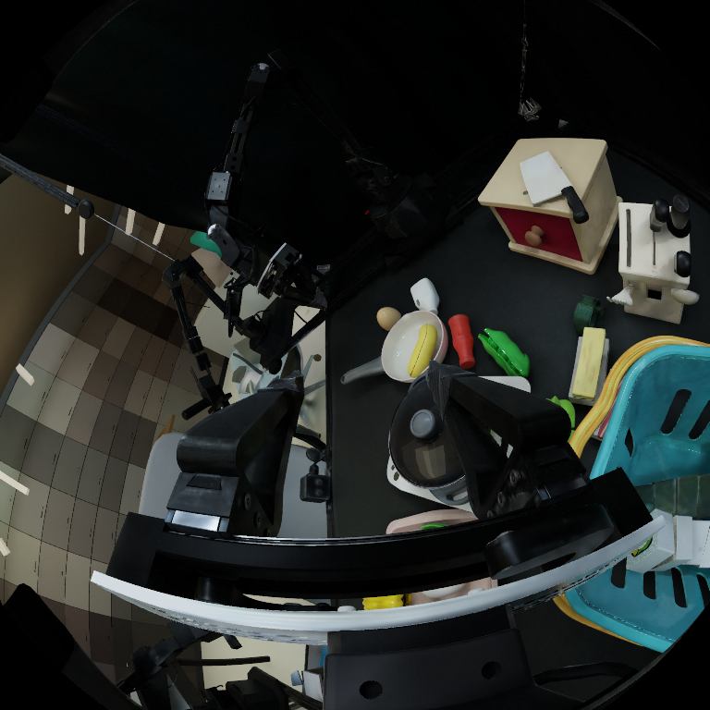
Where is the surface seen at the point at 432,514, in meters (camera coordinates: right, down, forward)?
(0.093, 0.193, 0.317)

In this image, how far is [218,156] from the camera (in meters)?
0.542

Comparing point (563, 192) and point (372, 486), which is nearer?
point (563, 192)

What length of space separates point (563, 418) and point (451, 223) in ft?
1.725

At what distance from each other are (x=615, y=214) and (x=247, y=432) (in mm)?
480

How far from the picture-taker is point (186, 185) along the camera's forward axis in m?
0.575

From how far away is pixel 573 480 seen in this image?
62 millimetres

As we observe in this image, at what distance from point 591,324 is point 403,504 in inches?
13.06

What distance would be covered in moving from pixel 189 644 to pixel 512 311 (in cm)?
69.4

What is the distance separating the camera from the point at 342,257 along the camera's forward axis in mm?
795

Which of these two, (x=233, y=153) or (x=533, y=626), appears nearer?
(x=533, y=626)

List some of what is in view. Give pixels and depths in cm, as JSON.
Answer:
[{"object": "yellow block", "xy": [593, 336], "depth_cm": 24.0}, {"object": "red toy", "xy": [463, 348], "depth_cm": 37.7}, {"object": "white cleaver", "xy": [545, 167], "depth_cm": 26.1}]

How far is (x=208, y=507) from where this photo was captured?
0.063 m

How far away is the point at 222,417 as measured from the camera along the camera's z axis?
89 millimetres

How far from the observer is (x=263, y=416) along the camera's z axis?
0.093 m

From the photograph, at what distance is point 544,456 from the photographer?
7.1 cm

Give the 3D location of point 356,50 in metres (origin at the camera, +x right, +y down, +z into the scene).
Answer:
(0.003, -0.639, 0.390)

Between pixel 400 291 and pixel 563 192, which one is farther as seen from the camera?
pixel 400 291
